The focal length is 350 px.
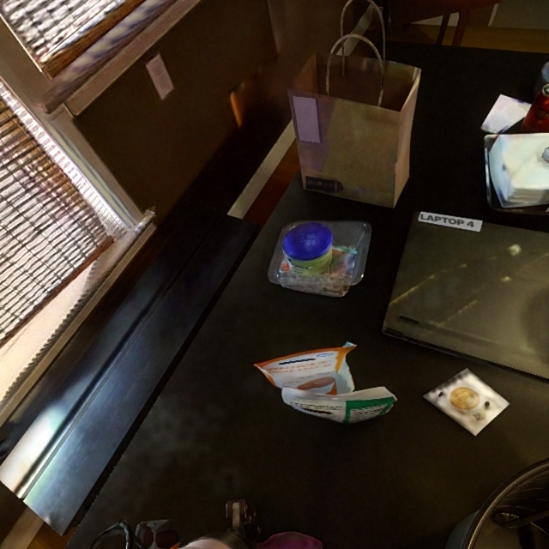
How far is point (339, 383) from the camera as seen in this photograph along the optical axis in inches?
22.92

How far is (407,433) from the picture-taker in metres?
0.561

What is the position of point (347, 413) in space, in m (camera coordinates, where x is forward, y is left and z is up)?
(0.471, -0.099, -0.189)

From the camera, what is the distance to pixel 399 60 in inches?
42.36

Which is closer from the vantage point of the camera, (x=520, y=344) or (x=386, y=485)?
(x=386, y=485)

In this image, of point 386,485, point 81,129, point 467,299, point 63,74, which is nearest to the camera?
point 386,485

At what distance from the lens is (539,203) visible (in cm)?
72.2

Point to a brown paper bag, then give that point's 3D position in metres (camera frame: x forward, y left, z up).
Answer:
[338,129], at (0.656, -0.121, 0.275)

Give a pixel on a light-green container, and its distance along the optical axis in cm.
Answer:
[325,262], 64.8 cm

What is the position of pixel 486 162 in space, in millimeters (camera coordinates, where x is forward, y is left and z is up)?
(767, -469, 247)

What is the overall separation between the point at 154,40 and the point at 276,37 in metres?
0.812

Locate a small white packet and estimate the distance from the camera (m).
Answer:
(479, 397), 0.567 m

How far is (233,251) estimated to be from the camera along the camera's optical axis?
1.196 meters

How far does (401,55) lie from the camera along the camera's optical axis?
1.087m

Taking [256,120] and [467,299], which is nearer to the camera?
[467,299]

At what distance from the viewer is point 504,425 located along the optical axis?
21.45 inches

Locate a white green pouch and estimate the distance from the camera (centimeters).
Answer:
(352, 405), 44.0 centimeters

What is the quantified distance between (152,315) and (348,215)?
0.721 metres

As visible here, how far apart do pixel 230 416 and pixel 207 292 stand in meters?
0.563

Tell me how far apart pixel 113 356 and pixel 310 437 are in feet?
2.432

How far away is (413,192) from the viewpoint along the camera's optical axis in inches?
31.77
